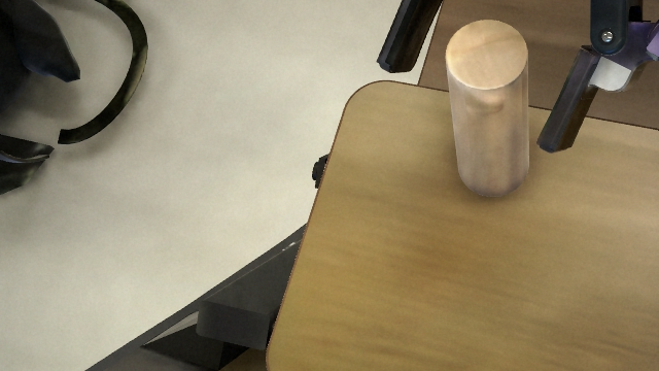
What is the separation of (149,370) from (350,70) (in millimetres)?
1032

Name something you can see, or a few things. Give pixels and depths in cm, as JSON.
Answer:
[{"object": "wooden column", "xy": [487, 88], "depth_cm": 47.2}]

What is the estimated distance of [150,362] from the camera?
0.571 meters

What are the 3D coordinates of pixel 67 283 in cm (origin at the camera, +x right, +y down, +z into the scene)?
(-29.3, 11.0, 149.7)

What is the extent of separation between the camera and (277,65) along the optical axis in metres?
1.585

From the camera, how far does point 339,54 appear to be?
1580mm

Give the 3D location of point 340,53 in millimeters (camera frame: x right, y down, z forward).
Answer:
(13, -156, 1580)

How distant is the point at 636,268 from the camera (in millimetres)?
531

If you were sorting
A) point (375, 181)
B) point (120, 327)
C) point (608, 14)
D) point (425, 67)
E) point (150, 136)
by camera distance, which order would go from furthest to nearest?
point (150, 136), point (120, 327), point (425, 67), point (375, 181), point (608, 14)

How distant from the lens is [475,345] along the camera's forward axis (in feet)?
1.726

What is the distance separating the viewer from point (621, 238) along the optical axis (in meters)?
0.537

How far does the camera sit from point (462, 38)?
48.2cm

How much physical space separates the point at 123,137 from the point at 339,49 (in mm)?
274

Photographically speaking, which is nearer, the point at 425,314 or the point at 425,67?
the point at 425,314

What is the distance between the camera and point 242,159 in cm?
153.6

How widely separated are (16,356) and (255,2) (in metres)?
0.508

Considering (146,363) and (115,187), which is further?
(115,187)

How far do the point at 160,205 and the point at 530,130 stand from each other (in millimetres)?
1001
